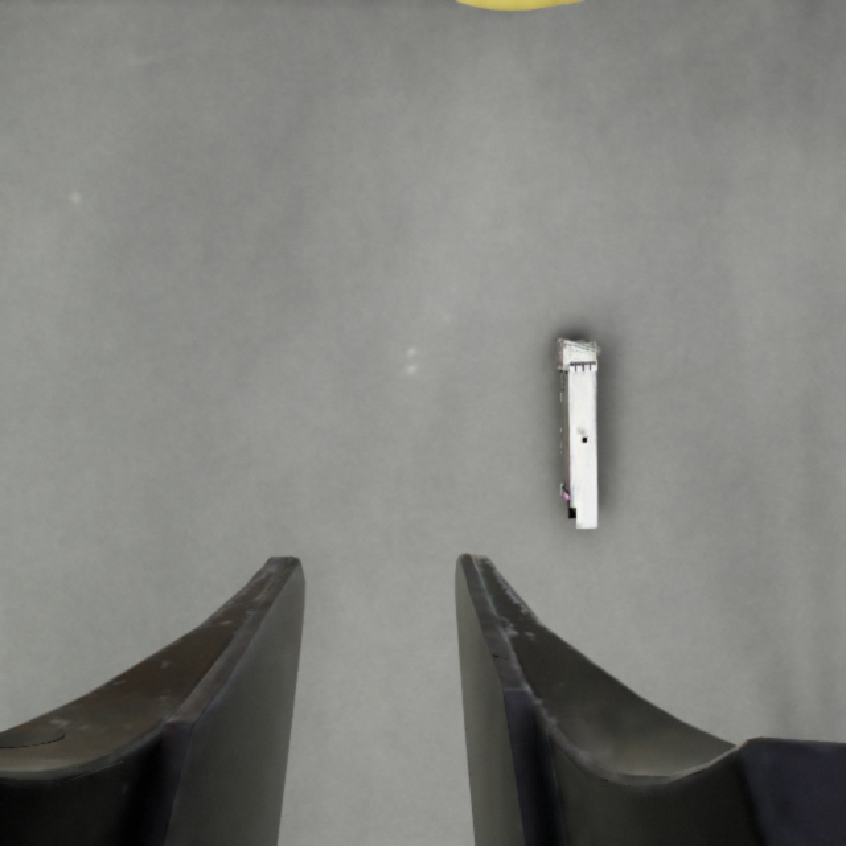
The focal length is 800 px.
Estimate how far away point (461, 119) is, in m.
0.240
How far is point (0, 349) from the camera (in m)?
0.245
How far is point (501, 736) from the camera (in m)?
0.088
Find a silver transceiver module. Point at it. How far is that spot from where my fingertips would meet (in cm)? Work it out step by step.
Where the fingertips would meet: at (379, 548), depth: about 14.2 cm
Silver transceiver module: at (580, 488), depth: about 23.8 cm
Ahead = object depth - fingertip depth = 23.8 - 14.2 = 9.6 cm
Right of the fingertips: about 5.5 cm
Down from the fingertips: about -0.3 cm
Total distance = sqrt(ahead^2 + right^2 + down^2) = sqrt(9.6^2 + 5.5^2 + (-0.3)^2) = 11.1 cm
